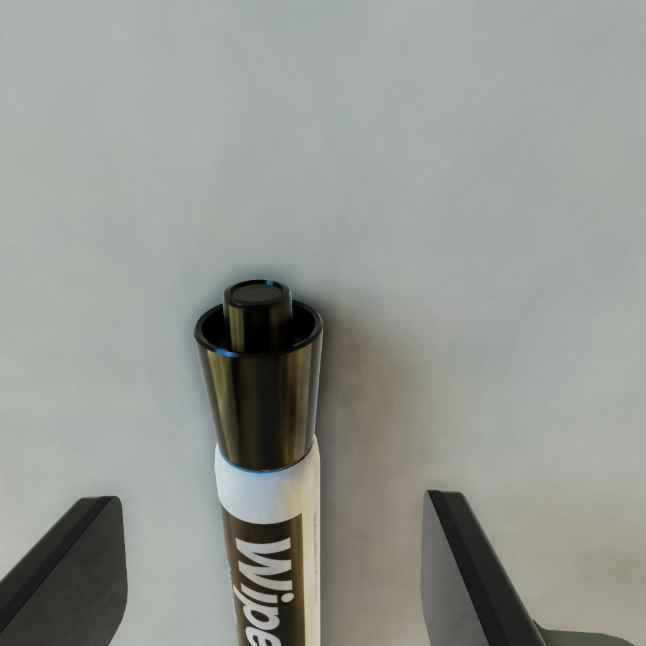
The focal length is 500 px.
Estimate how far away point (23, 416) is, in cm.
9.7
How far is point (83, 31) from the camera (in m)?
0.067
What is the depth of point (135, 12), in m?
0.066
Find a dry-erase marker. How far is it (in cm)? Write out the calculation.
Pixel: (264, 609)
Edges: (224, 540), (319, 540)
Span in pixels = 319 - 224 = 95 px
Physical span ≈ 1.8 cm
Distance from the camera = focal length × physical span / span in pixels = 500 × 1.8 / 95 = 9.5 cm
